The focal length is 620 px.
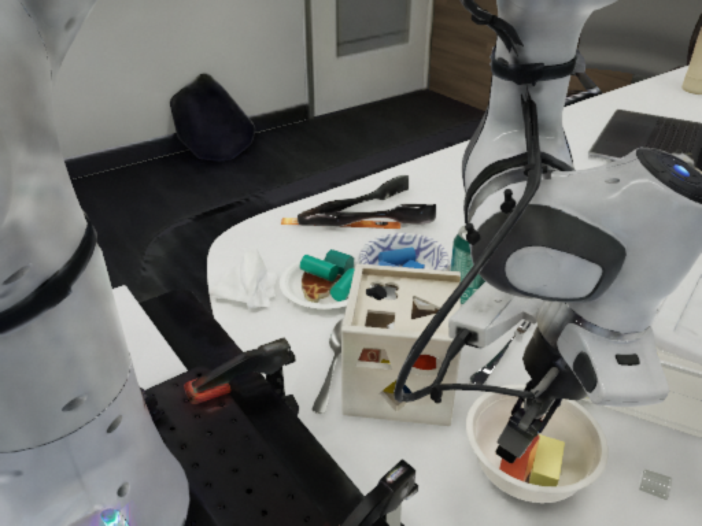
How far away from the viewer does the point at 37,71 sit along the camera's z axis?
246mm

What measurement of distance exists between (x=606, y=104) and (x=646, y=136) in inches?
10.54

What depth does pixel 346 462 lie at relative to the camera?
0.73m

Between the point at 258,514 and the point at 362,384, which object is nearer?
the point at 258,514

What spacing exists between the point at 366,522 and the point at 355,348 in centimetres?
27.4

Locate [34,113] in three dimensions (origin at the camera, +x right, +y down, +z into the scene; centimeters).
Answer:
(-11.8, -5.6, 23.0)

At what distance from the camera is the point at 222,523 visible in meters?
0.49

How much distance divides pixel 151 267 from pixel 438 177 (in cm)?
142.6

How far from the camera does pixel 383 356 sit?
0.86 metres

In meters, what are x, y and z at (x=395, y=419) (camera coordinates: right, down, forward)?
(0.057, 0.199, 0.784)

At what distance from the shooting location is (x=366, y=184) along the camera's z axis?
134.0cm

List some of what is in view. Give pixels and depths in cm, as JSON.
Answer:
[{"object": "crumpled tissue", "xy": [247, 286], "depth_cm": 98.0}, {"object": "white plate", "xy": [296, 296], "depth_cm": 97.7}, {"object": "dark green block", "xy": [348, 263], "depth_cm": 103.0}]

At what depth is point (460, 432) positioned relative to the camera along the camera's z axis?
30.35 inches

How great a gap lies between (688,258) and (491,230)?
14.8 cm

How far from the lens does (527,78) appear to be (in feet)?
1.59

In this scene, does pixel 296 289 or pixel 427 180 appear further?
pixel 427 180

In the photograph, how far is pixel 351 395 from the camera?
77.0 cm

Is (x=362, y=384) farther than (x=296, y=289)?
No
